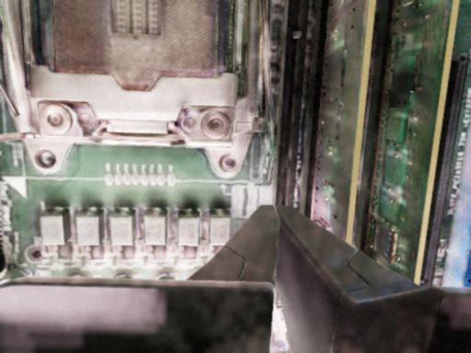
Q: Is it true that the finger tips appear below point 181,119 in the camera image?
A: Yep.
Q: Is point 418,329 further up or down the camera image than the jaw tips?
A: Down.
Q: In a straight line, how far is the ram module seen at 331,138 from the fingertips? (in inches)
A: 1.2 in.
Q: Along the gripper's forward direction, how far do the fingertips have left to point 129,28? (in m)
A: 0.024 m.
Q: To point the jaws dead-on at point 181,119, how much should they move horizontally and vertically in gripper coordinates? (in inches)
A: 1.1 in to the left, 1.0 in up.
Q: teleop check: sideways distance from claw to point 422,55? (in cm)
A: 3.8 cm to the right.
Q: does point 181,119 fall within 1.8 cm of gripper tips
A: Nope.
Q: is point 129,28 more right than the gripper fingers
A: Nope.
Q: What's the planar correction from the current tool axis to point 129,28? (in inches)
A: 1.7 in to the left, 2.0 in up.
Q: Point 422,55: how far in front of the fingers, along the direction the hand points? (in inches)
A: 0.3 in.
